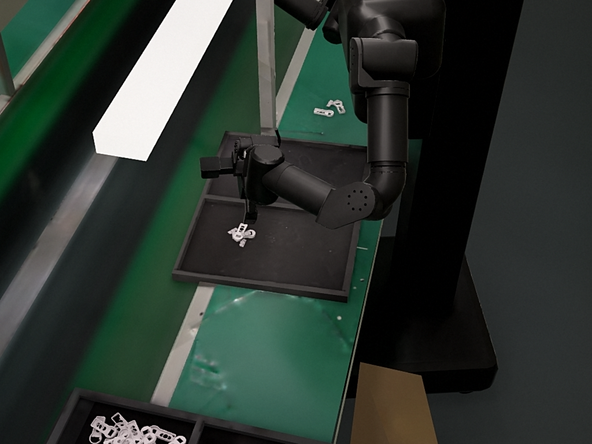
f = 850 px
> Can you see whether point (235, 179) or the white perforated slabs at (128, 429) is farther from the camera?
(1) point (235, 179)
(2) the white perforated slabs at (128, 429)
(1)
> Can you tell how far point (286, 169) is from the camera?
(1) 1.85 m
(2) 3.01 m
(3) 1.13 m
(1)
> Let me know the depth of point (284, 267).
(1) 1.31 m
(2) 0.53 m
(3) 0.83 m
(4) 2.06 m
(4)
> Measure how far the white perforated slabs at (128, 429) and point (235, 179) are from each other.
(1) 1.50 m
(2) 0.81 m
(2)
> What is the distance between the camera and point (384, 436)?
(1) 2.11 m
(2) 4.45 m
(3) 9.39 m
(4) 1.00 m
(1)
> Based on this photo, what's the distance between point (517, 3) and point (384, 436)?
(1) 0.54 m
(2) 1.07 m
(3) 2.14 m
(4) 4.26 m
(2)
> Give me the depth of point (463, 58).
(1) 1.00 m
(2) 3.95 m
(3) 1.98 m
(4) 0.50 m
(3)
